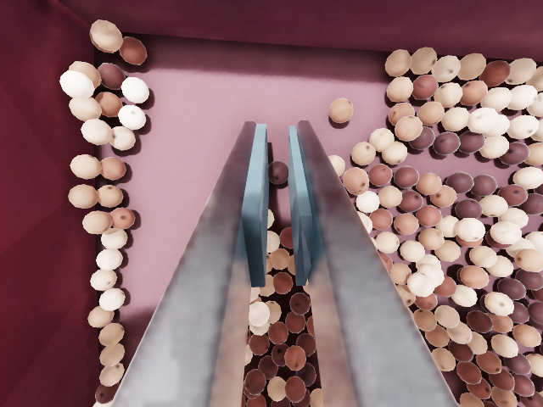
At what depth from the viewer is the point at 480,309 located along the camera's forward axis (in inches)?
3.66

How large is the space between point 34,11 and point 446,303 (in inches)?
6.33

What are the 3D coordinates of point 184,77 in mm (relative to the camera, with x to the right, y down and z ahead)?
(-30, -44, 84)

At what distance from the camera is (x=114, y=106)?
7.9 cm

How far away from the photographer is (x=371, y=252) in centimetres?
3.1

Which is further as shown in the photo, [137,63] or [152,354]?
[137,63]

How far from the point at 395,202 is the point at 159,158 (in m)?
0.084

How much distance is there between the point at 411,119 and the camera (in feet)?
0.236

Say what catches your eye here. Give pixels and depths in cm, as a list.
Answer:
- off-white bead (520, 71): 7.4 cm

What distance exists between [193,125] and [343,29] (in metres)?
0.057

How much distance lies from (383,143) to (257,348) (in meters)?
0.085

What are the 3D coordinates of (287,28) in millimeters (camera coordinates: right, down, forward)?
(5, -54, 73)

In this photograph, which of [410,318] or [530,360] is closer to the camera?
[410,318]

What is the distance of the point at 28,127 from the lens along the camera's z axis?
0.065m

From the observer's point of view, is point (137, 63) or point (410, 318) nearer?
point (410, 318)

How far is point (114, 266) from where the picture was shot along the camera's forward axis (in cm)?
8.7

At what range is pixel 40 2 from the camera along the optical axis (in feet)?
0.213

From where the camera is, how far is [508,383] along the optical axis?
0.089 metres
